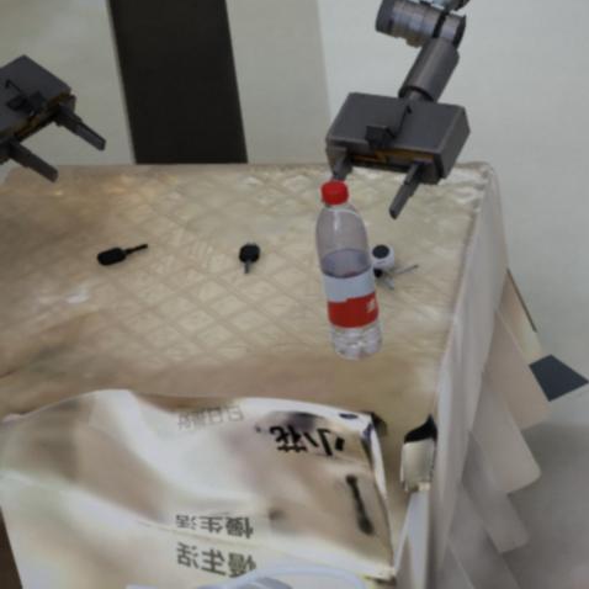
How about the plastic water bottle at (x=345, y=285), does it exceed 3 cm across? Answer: Yes.
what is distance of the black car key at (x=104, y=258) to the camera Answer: 361 cm.
